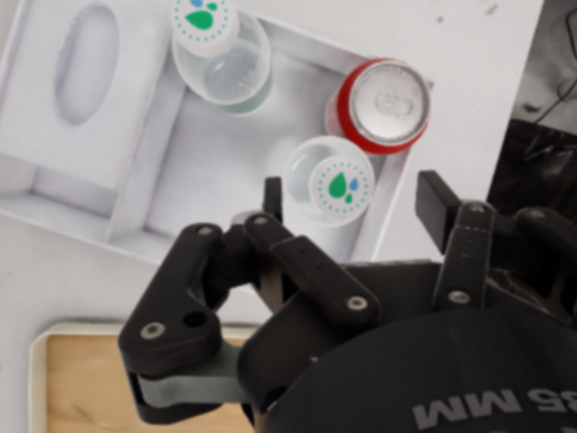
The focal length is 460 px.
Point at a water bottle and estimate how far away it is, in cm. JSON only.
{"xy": [245, 80], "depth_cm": 27.3}
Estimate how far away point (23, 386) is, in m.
0.423
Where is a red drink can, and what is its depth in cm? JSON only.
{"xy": [383, 125], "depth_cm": 30.2}
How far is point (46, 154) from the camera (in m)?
0.330
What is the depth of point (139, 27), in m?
0.327
